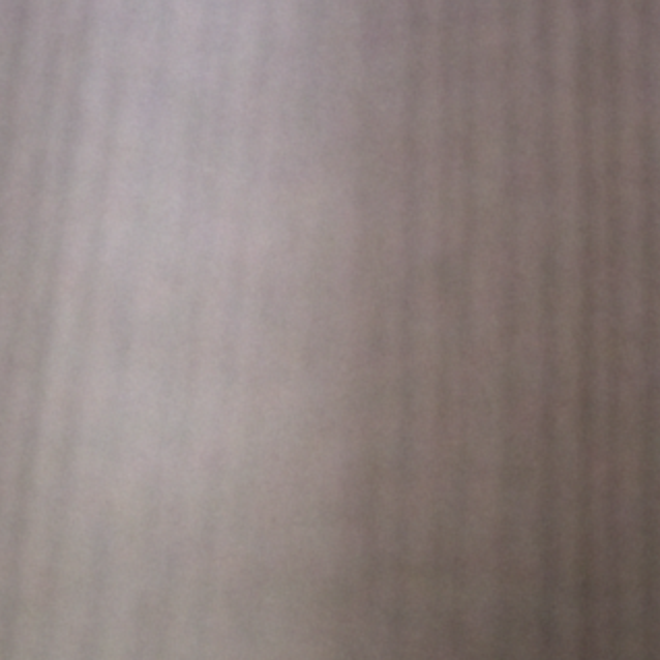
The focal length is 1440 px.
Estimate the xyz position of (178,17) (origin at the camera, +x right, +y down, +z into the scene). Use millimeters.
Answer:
(-12, -25, 117)

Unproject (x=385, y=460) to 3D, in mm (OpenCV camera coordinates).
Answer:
(4, 10, 108)

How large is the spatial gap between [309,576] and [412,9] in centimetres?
4.6

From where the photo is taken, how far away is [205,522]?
0.354ft

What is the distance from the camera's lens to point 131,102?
0.380 feet

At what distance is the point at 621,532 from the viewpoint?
106 millimetres

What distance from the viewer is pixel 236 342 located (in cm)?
11.1

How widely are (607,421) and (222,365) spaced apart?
0.03 meters

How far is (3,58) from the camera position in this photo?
0.385ft

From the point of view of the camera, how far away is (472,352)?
4.32 inches

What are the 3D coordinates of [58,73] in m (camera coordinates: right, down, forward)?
(-0.021, -0.020, 0.117)

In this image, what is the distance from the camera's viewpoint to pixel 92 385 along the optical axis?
111mm

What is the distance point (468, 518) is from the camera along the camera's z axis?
0.11 m

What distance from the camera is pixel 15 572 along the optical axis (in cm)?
10.8
